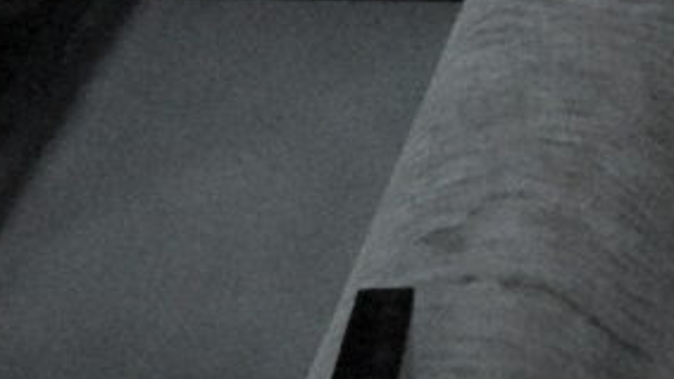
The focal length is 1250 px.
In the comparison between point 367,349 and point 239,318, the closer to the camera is point 367,349.
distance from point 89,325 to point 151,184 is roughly 0.9 ft
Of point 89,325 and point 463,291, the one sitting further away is point 89,325.
